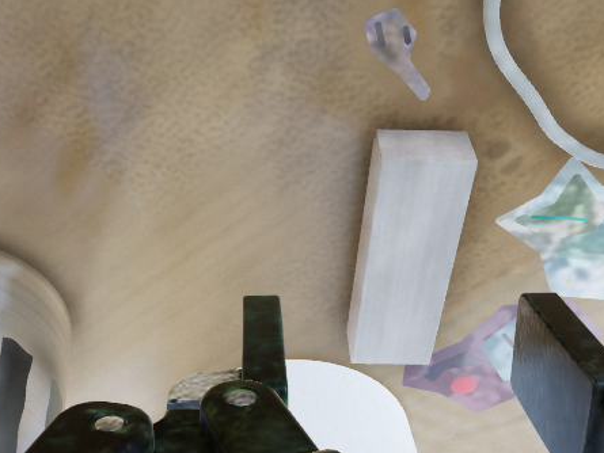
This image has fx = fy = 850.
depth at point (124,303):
26 cm.
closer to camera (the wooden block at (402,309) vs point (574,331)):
Point (574,331).
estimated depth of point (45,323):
24 cm.
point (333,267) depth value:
26 cm.
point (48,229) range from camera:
24 cm.
